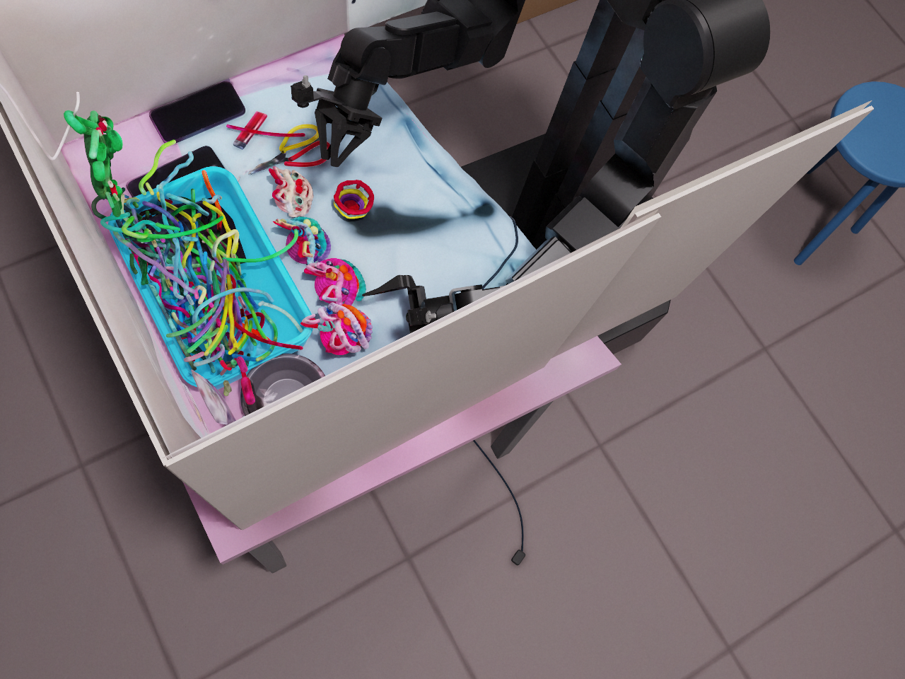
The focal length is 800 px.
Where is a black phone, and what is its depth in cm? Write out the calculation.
Location: (174, 126)
Opposite edges: (156, 129), (238, 96)
Apparent size = √((238 − 156)² + (129 − 96)²) = 88 px
Actual size ≈ 16.9 cm
Depth = focal length × actual size / apparent size = 800 × 16.9 / 88 = 153.6 cm
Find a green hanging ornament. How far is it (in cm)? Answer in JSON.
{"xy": [104, 145], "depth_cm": 98.6}
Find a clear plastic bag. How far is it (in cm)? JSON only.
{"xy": [185, 404], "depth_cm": 109.3}
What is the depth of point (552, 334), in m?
1.181
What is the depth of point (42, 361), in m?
2.081
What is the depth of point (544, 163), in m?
1.742
